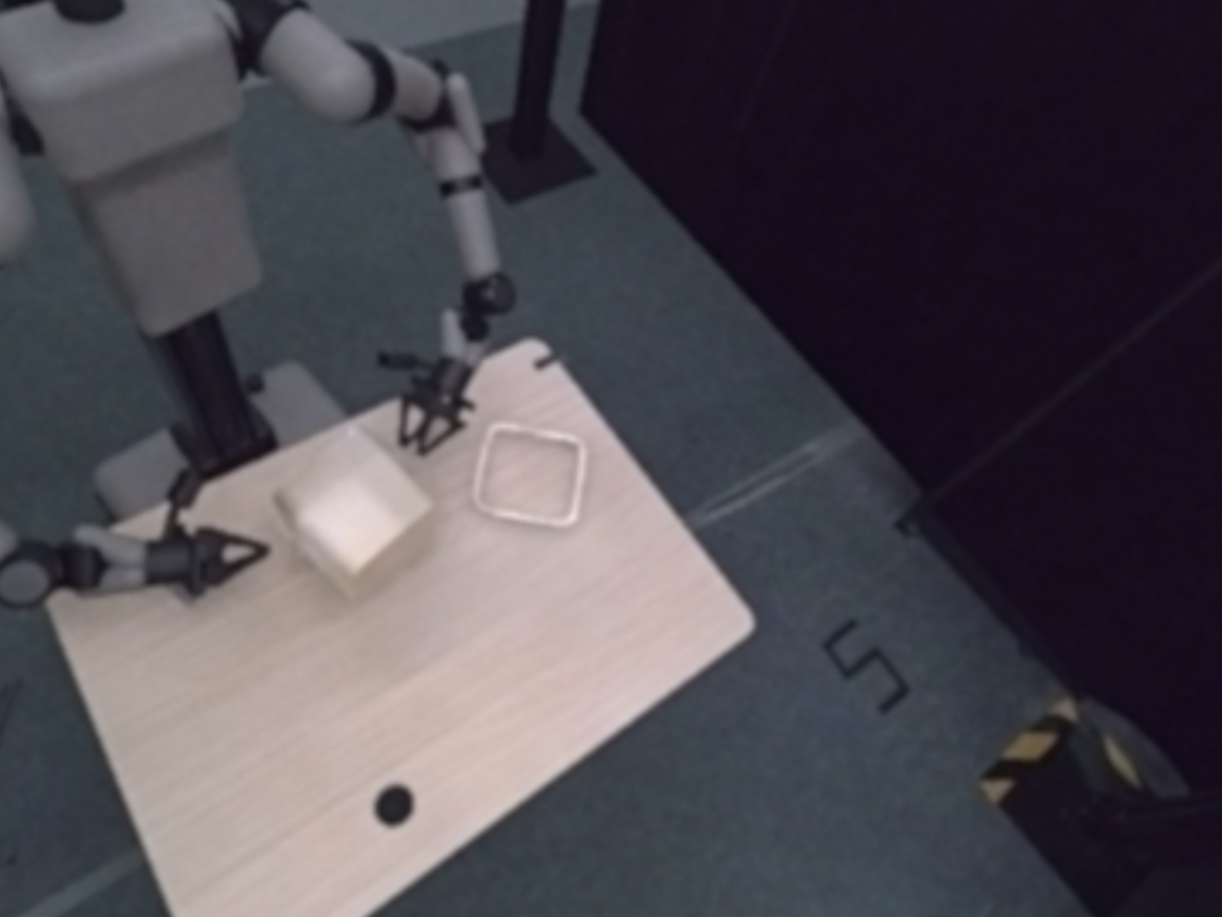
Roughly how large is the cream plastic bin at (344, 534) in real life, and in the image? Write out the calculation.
Actual size ≈ 15.6 cm
Opposite edges: (322, 567), (413, 482)
Size in pixels = √((413 - 322)² + (567 - 482)²) = 125 px
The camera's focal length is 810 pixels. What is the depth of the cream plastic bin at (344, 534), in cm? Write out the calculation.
Depth = focal length × actual size / size in pixels = 810 × 15.6 / 125 = 101.1 cm
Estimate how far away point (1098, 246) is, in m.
1.518
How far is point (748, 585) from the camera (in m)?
1.899
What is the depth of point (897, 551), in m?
2.018
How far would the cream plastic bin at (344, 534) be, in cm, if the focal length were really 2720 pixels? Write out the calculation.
Depth = focal length × actual size / size in pixels = 2720 × 15.6 / 125 = 339.5 cm
